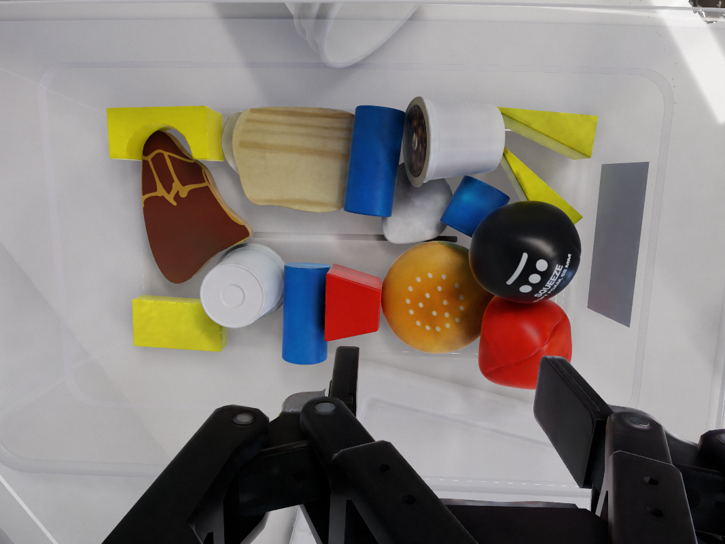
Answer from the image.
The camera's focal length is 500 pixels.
Which of the point at x=396, y=327 and the white coffee pod at x=439, y=150 is the camera farther from? -> The point at x=396, y=327 sits farther back.
Range to the toy steak at x=178, y=196? -> That's 31.1 cm.
Report the depth difference of the toy red block at x=359, y=294 with respect to the point at x=319, y=518. -> Close to 17.5 cm.
What's the camera's distance to the small white container at x=232, y=295? -> Estimated at 28.8 cm.
Of the yellow toy wedge at x=556, y=133 and the point at x=382, y=443, which has the smaller depth? -> The point at x=382, y=443 is in front.
what depth is the point at x=275, y=303 at -> 32.1 cm, roughly.
I need to know: is the point at x=377, y=526 nearer the camera than the point at x=480, y=124 is? -> yes
is the point at x=517, y=539 closer than 20 cm to the camera -> yes
